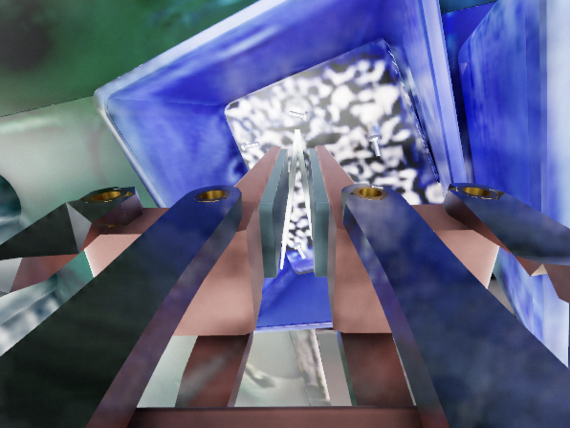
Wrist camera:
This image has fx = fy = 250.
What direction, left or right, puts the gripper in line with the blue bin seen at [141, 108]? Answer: left
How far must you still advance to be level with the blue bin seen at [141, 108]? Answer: 0.7 cm
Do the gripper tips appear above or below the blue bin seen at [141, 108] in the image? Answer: below
